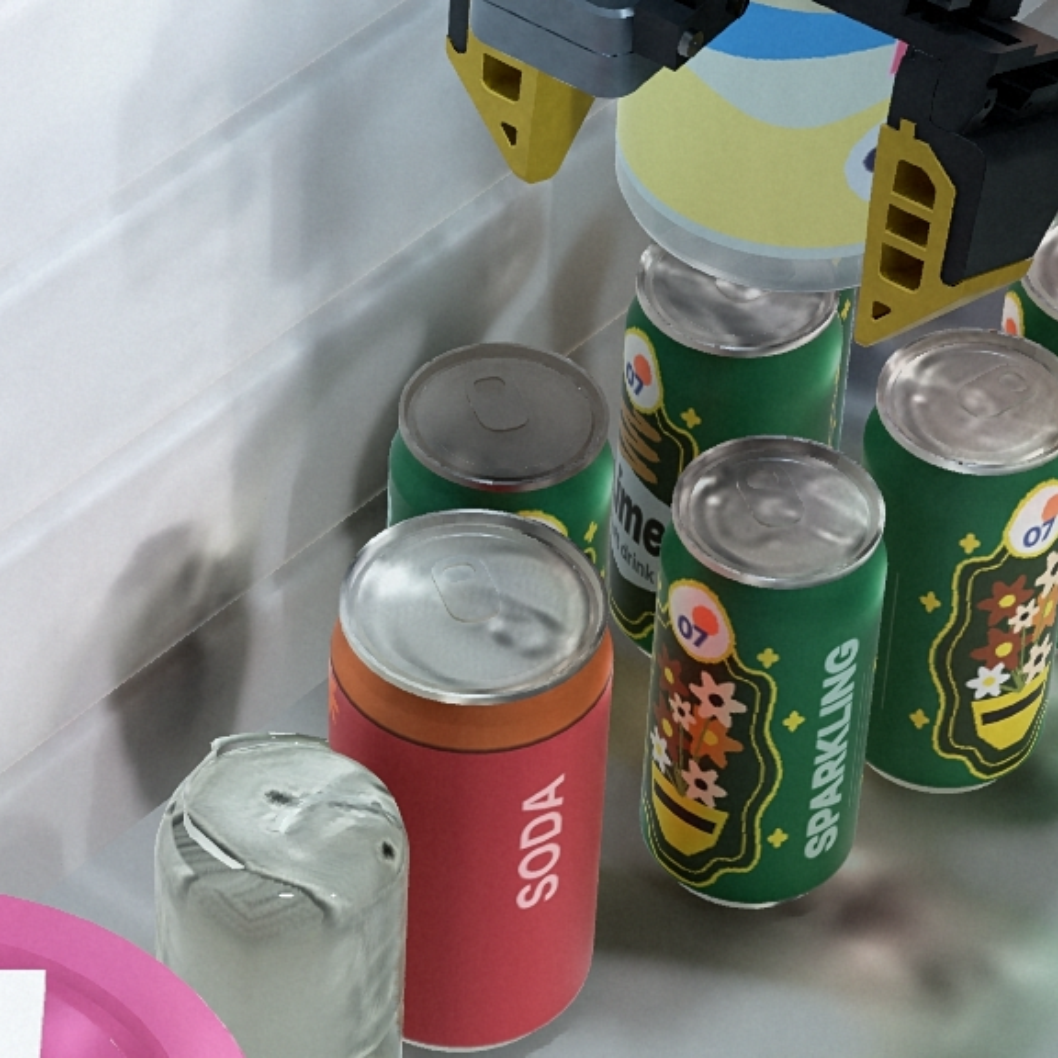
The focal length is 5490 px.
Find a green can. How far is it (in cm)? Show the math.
Location: (761, 750)
Edges: (746, 907), (783, 435)
Size in pixels = sqrt((783 - 746)**2 + (907 - 435)**2) = 473 px
Real size ~ 12.6 cm
Depth = focal length * real size / size in pixels = 5490 * 12.6 / 473 = 146.2 cm
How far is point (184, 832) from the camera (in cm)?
127.3
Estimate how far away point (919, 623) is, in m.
1.408
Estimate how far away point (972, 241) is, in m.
1.195
